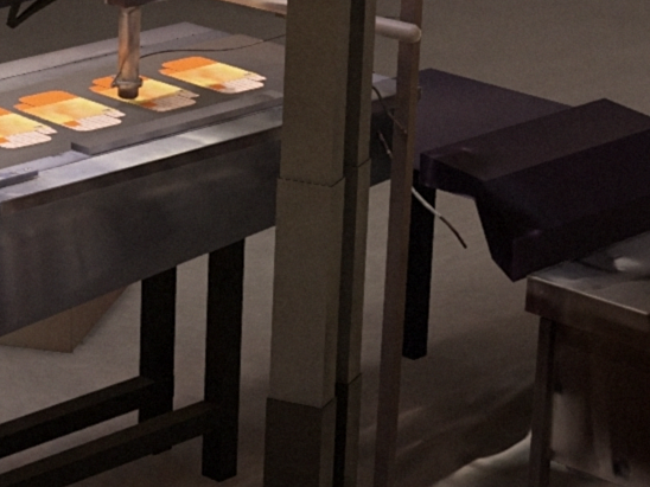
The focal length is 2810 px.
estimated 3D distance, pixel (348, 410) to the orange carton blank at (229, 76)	1.00m
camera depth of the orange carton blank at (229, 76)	4.62m
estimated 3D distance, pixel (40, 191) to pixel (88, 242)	0.17m
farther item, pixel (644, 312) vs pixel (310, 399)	Pixel (644, 312)
